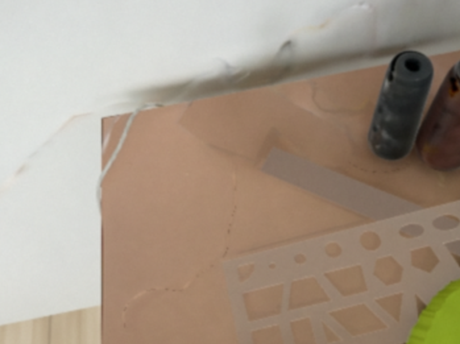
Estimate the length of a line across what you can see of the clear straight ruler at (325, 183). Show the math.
True span ≈ 12.6 cm
Edges: (266, 159), (401, 214)
Apparent span = sqrt((401 - 266)^2 + (214 - 159)^2) = 146 px
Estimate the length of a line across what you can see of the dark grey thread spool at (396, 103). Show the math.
True span ≈ 3.5 cm
Edges: (378, 98), (422, 112)
Apparent span = sqrt((422 - 378)^2 + (112 - 98)^2) = 46 px
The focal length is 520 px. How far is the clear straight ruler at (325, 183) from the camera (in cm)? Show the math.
Depth = focal length * true span / apparent span = 520 * 12.6 / 146 = 44.9 cm
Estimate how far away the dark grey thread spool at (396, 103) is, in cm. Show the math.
Depth = focal length * true span / apparent span = 520 * 3.5 / 46 = 39.6 cm
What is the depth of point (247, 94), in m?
0.529
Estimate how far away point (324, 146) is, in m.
0.487
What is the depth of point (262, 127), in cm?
50.4
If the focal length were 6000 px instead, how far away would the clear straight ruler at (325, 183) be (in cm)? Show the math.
Depth = focal length * true span / apparent span = 6000 * 12.6 / 146 = 517.8 cm
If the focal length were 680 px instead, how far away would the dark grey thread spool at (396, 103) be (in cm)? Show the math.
Depth = focal length * true span / apparent span = 680 * 3.5 / 46 = 51.7 cm
